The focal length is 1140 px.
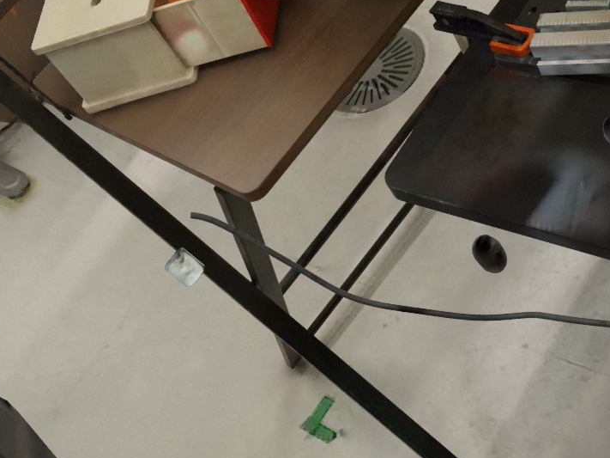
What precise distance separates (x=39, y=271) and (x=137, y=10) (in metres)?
1.239

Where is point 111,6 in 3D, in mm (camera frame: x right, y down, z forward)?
(-210, -241, 1239)

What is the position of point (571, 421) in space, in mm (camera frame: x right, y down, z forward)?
(380, 274, 1629)

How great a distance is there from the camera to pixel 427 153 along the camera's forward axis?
41.24 inches

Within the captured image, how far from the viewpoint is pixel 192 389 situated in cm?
198.1

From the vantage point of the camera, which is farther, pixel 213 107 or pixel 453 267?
pixel 453 267

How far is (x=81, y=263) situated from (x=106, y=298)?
13.2 cm

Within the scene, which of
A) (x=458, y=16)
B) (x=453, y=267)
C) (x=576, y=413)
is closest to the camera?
(x=458, y=16)

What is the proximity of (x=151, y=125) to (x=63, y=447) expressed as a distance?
0.950 metres

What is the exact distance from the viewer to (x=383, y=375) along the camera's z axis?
182.0cm

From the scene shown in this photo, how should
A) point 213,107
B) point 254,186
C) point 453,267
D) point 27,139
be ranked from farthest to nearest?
point 27,139
point 453,267
point 213,107
point 254,186

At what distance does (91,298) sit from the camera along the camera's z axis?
7.324ft

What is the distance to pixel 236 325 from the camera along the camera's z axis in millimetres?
2022

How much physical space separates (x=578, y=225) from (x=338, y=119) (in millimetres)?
1313

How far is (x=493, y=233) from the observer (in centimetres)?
188.4

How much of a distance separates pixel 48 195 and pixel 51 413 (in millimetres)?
573

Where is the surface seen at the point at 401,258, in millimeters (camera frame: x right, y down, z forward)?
(165, 50, 1941)

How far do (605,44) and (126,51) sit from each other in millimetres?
535

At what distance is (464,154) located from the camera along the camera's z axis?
1.027 meters

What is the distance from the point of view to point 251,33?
123.5cm

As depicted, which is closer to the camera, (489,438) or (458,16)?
(458,16)

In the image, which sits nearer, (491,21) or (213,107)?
(491,21)

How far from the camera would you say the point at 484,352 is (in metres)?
1.760
